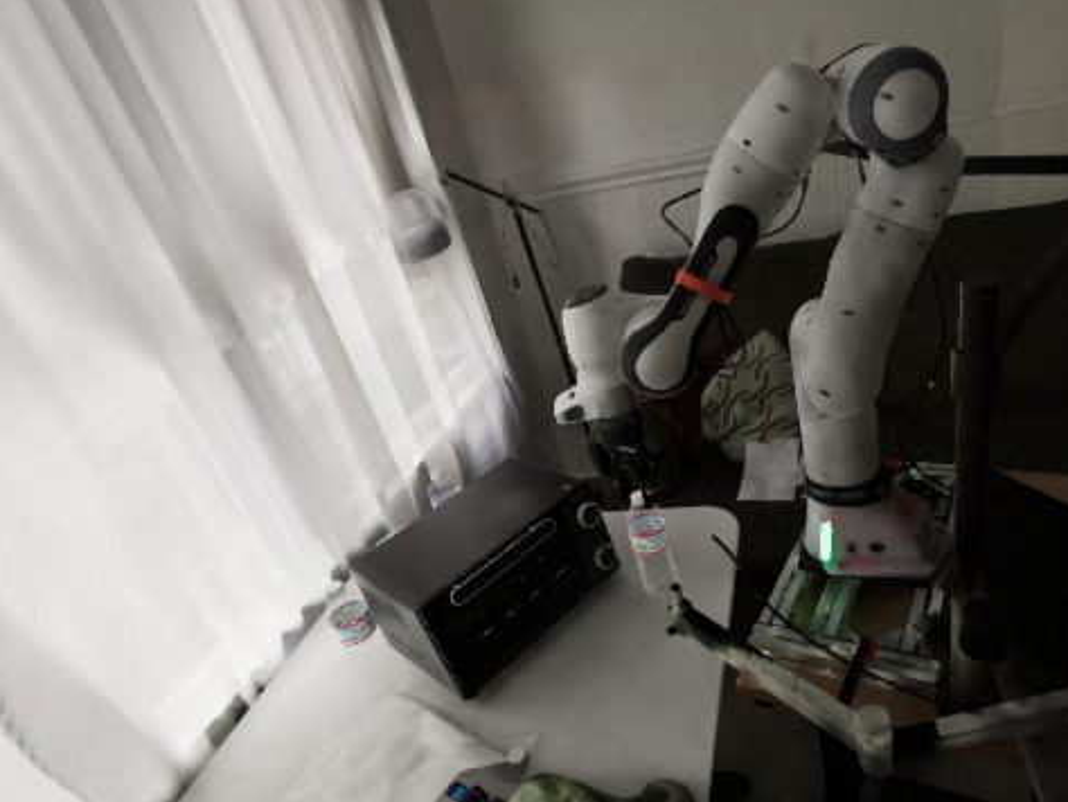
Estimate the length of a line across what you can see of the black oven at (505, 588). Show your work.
Real size ≈ 28.6 cm
Endpoints: (445, 500), (538, 637)
Size in pixels = sqrt((538 - 445)^2 + (637 - 500)^2) = 166 px
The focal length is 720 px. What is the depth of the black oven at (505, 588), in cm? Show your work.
Depth = focal length * real size / size in pixels = 720 * 28.6 / 166 = 124.0 cm
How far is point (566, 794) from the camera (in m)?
0.915
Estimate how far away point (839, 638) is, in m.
1.031
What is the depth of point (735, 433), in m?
2.132
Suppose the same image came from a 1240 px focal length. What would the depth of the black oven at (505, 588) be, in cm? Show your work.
Depth = focal length * real size / size in pixels = 1240 * 28.6 / 166 = 213.6 cm
